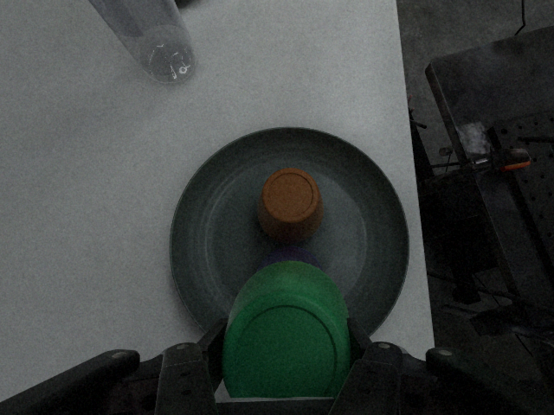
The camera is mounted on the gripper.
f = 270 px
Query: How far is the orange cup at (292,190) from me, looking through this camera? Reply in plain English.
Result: Maybe 24.2 centimeters.
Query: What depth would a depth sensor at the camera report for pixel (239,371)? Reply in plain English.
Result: It's about 10.8 centimeters away.
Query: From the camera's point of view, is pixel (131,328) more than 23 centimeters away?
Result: Yes
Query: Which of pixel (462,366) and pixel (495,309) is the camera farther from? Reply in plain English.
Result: It's pixel (495,309).
